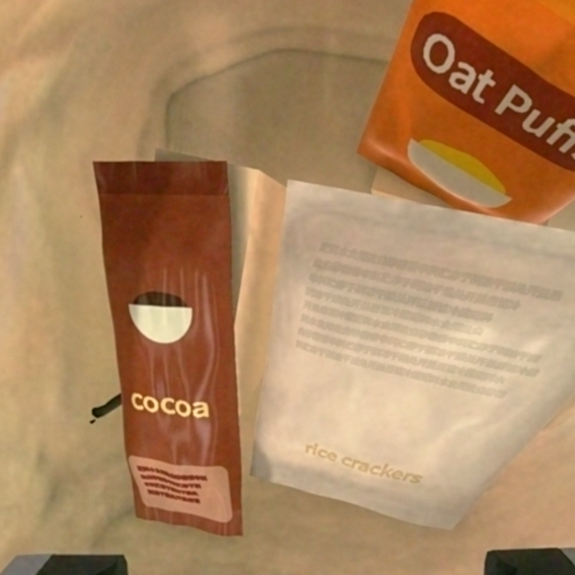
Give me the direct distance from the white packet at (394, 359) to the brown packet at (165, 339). 71 millimetres
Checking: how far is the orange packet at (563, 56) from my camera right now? 200 millimetres
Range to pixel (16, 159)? 188 millimetres
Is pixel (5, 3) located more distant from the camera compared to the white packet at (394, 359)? no
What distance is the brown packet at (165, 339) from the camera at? 183 millimetres
